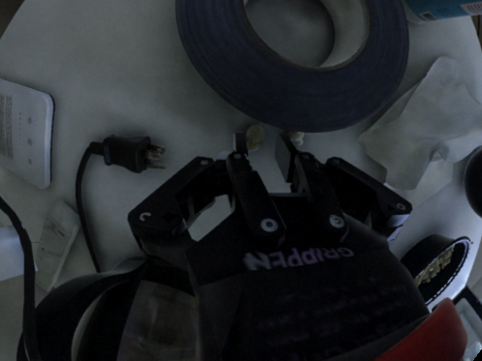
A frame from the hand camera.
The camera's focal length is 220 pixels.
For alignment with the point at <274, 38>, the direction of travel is right.
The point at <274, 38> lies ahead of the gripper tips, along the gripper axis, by 1 inch.
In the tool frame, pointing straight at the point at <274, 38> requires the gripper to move up.
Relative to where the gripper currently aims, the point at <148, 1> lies 3 inches to the left and 5 inches up.
